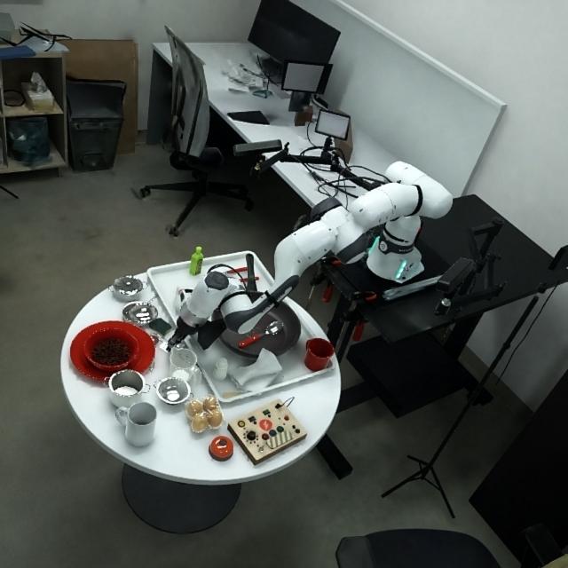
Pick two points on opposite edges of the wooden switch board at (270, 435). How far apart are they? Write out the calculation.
Physical size ≈ 15.1 cm
Opposite edges: (256, 409), (279, 452)
Size in pixels = √((279 − 256)² + (452 − 409)²) = 49 px
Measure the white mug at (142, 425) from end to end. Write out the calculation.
Physical size ≈ 11.7 cm
Opposite edges: (132, 405), (150, 441)
Size in pixels = √((150 − 132)² + (441 − 405)²) = 40 px
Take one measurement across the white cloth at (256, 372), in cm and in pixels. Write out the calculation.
Physical size ≈ 15.7 cm
Opposite edges: (237, 388), (276, 358)
Size in pixels = √((276 − 237)² + (388 − 358)²) = 49 px
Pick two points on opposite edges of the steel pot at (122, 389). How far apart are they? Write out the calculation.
Physical size ≈ 10.2 cm
Opposite edges: (111, 396), (143, 379)
Size in pixels = √((143 − 111)² + (396 − 379)²) = 36 px
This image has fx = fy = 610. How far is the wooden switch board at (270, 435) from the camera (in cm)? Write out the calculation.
Depth = focal length × physical size ÷ size in pixels = 610 × 15.1 ÷ 49 = 188.0 cm
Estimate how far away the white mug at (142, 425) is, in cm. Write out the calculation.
Depth = focal length × physical size ÷ size in pixels = 610 × 11.7 ÷ 40 = 178.4 cm
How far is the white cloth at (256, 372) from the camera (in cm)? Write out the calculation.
Depth = focal length × physical size ÷ size in pixels = 610 × 15.7 ÷ 49 = 195.4 cm
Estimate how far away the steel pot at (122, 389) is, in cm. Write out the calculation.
Depth = focal length × physical size ÷ size in pixels = 610 × 10.2 ÷ 36 = 172.8 cm
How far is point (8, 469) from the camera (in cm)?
233.7
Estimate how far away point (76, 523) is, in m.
2.239
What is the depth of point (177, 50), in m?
3.252
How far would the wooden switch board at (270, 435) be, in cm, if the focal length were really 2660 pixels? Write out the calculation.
Depth = focal length × physical size ÷ size in pixels = 2660 × 15.1 ÷ 49 = 819.7 cm
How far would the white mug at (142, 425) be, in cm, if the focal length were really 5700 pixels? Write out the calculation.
Depth = focal length × physical size ÷ size in pixels = 5700 × 11.7 ÷ 40 = 1667.2 cm
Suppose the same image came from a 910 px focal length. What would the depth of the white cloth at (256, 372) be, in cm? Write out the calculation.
Depth = focal length × physical size ÷ size in pixels = 910 × 15.7 ÷ 49 = 291.6 cm
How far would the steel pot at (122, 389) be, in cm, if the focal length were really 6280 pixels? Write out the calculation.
Depth = focal length × physical size ÷ size in pixels = 6280 × 10.2 ÷ 36 = 1779.3 cm
